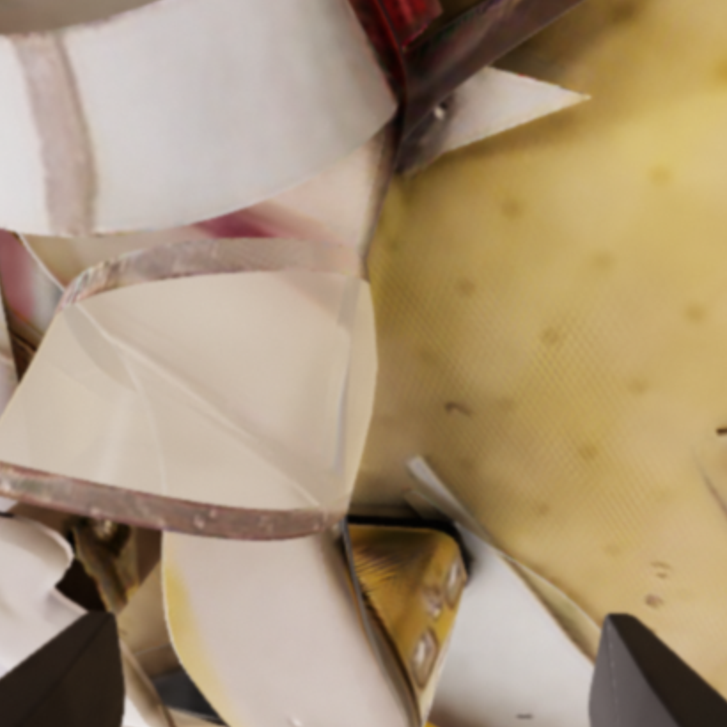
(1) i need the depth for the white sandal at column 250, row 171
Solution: About 17 cm.
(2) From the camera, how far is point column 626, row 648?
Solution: I'd say 10 cm.
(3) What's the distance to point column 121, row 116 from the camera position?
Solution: Looks like 17 cm.
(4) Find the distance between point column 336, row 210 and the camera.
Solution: 20 cm or so.
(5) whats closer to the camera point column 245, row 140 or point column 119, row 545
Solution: The nearer one is point column 245, row 140.
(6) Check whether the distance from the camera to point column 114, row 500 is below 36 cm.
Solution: yes
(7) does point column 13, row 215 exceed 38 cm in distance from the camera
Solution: no
